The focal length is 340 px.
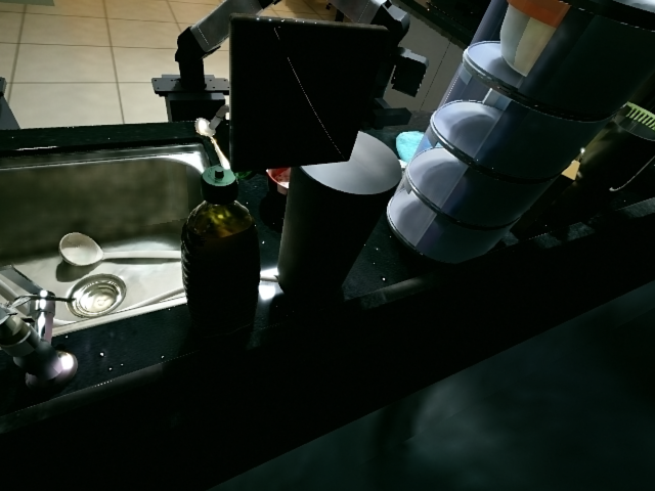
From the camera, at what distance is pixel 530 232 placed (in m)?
0.794

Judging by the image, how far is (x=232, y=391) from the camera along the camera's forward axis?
0.392 meters

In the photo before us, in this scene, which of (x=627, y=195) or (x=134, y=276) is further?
(x=627, y=195)

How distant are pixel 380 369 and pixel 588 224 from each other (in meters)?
0.595

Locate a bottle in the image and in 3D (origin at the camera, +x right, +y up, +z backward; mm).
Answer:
(211, 257), at (-117, -12, -334)

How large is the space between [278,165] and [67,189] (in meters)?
0.704

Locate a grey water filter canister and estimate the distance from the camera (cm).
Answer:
[309,266], 46.0 cm

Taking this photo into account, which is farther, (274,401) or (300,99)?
(274,401)

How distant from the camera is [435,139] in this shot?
0.546m

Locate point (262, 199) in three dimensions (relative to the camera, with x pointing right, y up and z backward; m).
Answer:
(-0.131, 0.091, -0.672)

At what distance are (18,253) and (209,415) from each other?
0.564 m

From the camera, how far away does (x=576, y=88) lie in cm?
40.0

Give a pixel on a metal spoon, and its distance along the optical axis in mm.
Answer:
[201, 125], 780 mm

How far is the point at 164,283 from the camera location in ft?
2.469

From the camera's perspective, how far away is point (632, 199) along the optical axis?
1.003 meters

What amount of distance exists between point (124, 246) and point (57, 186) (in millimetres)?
180

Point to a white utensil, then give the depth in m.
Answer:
(86,253), 0.751 m

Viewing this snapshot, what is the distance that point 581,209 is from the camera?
78.6cm

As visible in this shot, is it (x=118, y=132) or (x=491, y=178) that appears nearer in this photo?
(x=491, y=178)

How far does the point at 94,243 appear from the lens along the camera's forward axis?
754mm

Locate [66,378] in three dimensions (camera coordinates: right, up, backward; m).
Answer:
(-0.312, -0.159, -0.392)
